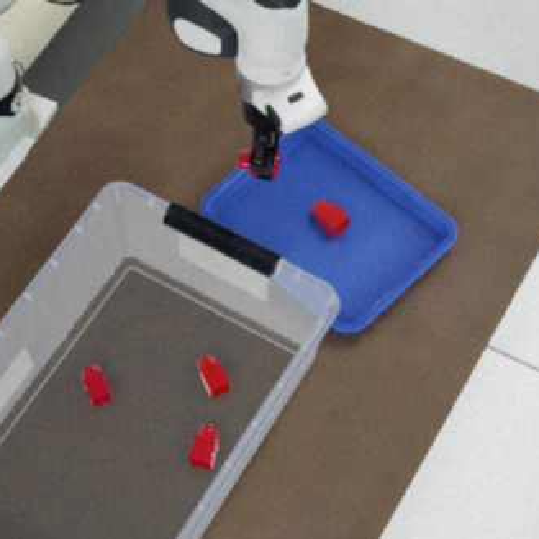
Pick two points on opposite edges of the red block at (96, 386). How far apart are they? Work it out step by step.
True size ≈ 6.2 cm
Edge pixels: (88, 365), (103, 404)
Size in pixels = √((103 - 88)² + (404 - 365)²) = 42 px
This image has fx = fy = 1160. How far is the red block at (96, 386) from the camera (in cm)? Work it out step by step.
Depth = focal length × true size / size in pixels = 1160 × 6.2 / 42 = 171.2 cm
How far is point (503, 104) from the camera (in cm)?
192.5
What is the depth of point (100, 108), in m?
1.973
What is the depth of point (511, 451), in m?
1.636
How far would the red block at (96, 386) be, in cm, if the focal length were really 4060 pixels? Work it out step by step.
Depth = focal length × true size / size in pixels = 4060 × 6.2 / 42 = 599.3 cm
